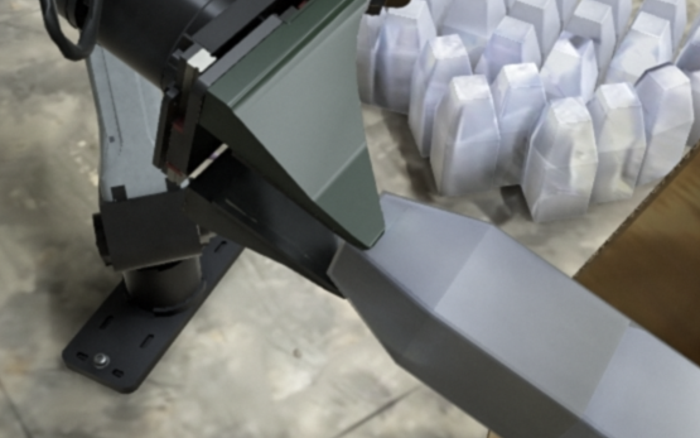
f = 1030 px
(1) the spot at (119, 189) further than 1300mm from cam
Reply YES or NO.
Solution: NO
(2) how far between the spot at (617, 125) and the spot at (602, 43)
(in mm) Answer in a sentence.
Solution: The spot at (617, 125) and the spot at (602, 43) sit about 116mm from each other.
(3) In this picture, how far from the camera is the spot at (617, 125)? (in mm) Answer in a sentence.
Solution: The camera sees the spot at (617, 125) at a depth of 910mm.
(4) What distance is the spot at (602, 43) from the camera at? (in mm) Tell me briefly.
Solution: The spot at (602, 43) sits 986mm from the camera.
(5) Which is closer to where the photo was taken from, the spot at (371, 225) or the spot at (496, 65)? Answer in a sentence.
Solution: Comparing the spot at (371, 225) and the spot at (496, 65), the smaller distance from the camera belongs to the spot at (371, 225).
(6) How far is the spot at (565, 138) from me, looking through this camera? (in mm) Tell me briefly.
Solution: The spot at (565, 138) appears at a camera distance of 894mm.
(7) Can you tell how far the spot at (52, 295) is from the camera? (in mm) Tell me briefly.
Solution: The camera is separated from the spot at (52, 295) by 917mm.
(8) Estimate the distance that separates the spot at (496, 65) and the spot at (119, 189). (in mm) Answer in a sentence.
Solution: The straight-line distance between the spot at (496, 65) and the spot at (119, 189) is 391mm.
